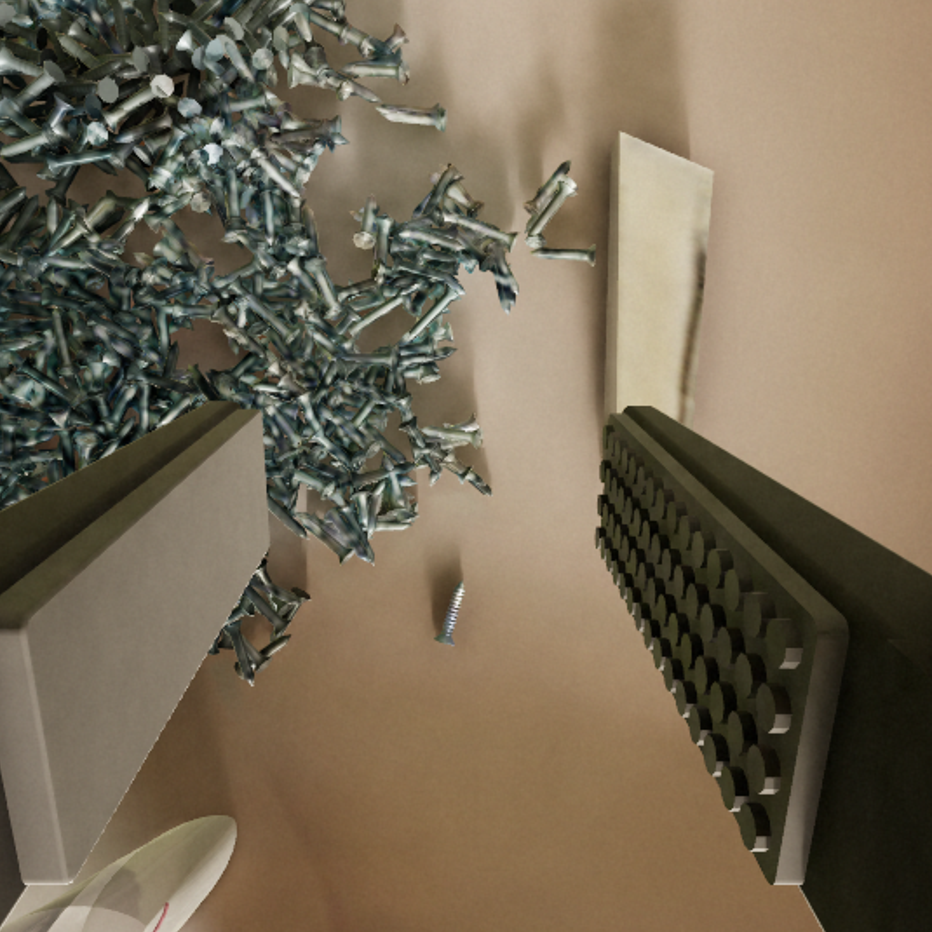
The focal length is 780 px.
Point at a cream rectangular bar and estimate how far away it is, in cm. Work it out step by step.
Location: (659, 305)
Opposite edges: (608, 278), (703, 285)
Apparent size = √((703 − 608)² + (285 − 278)²) = 95 px
True size ≈ 2.8 cm
Distance = focal length × true size ÷ apparent size = 780 × 2.8 ÷ 95 = 23.0 cm
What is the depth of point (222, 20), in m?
0.232
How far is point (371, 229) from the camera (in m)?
0.232
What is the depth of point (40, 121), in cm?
23.6
